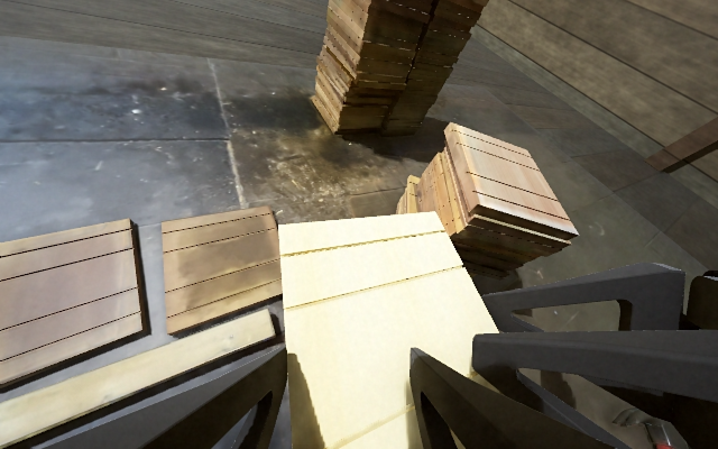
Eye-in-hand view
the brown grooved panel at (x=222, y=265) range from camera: 10.1 inches
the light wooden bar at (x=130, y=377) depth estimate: 7.1 inches
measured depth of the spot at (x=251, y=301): 9.6 inches
